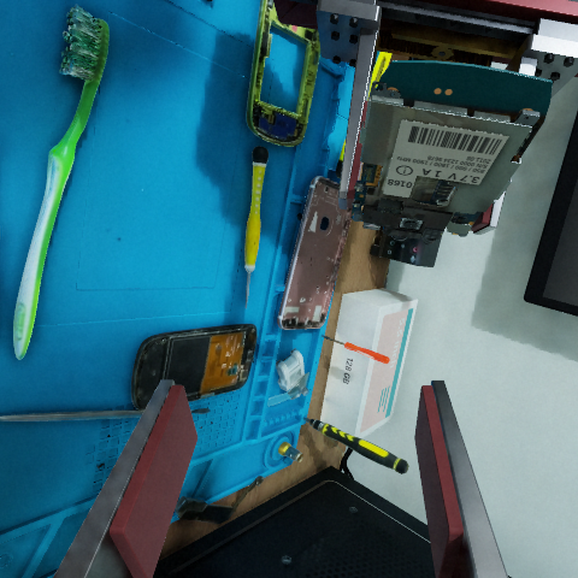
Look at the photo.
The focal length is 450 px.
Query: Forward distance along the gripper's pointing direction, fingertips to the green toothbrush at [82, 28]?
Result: 16 centimetres or so.
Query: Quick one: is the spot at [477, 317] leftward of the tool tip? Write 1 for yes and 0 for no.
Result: 0
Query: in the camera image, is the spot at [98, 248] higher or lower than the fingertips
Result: The spot at [98, 248] is higher in the camera image.
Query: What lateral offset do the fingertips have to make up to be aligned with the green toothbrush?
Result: 12 centimetres left.
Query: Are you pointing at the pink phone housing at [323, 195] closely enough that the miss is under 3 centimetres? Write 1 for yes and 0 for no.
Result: 0
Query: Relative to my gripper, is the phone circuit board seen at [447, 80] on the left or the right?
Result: Right for the phone circuit board seen at [447, 80].
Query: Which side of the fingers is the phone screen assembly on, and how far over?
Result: From here, 10 centimetres left.
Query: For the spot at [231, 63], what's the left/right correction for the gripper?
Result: I'd say 6 centimetres left.
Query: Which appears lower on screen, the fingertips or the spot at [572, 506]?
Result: In the camera image, the spot at [572, 506] appears lower than the fingertips.
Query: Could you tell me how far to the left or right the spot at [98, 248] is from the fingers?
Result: Probably 13 centimetres left.
